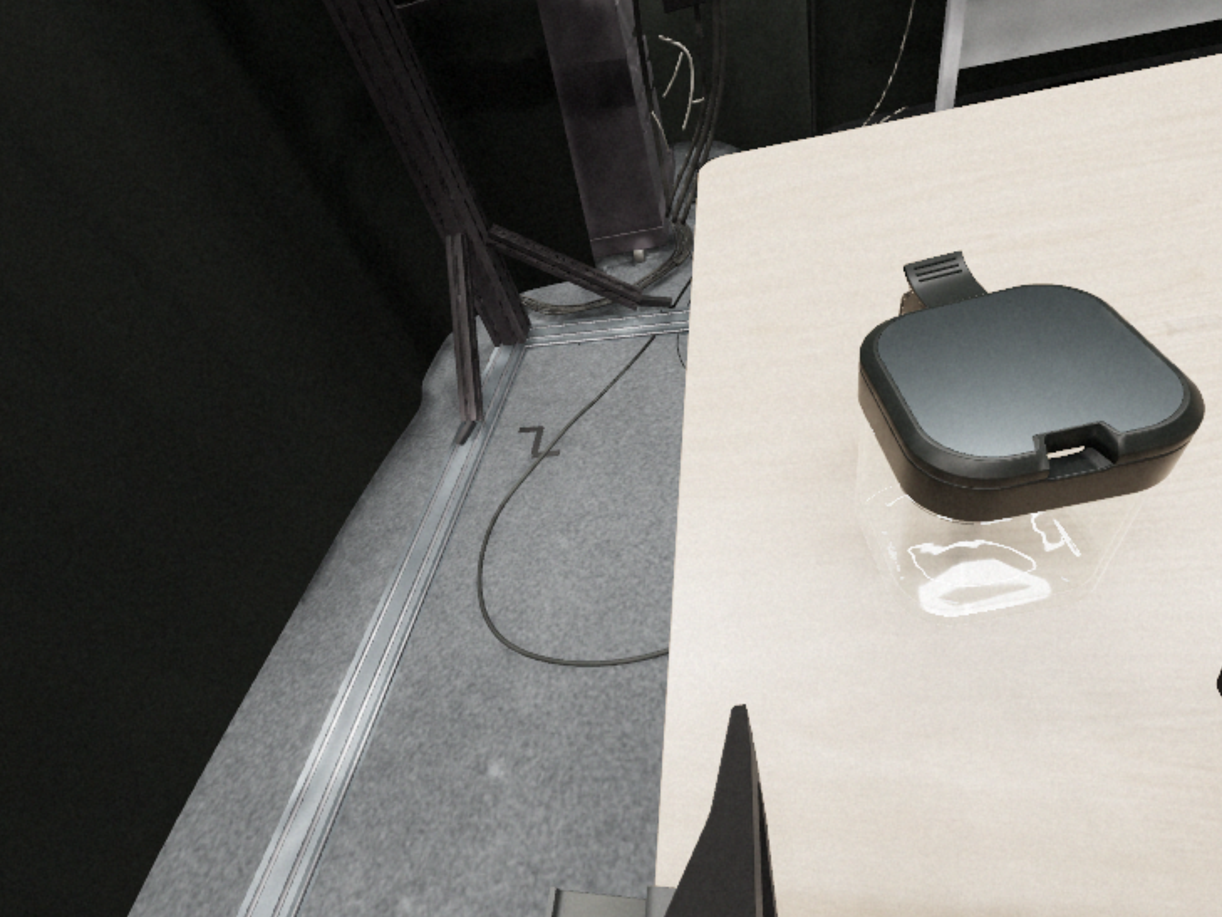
Q: Would you mind estimating how wide the jar is (millimetres)?
A: 89 mm.
Q: Estimate how far from the lens the jar is. Measure in millimetres.
A: 167 mm.
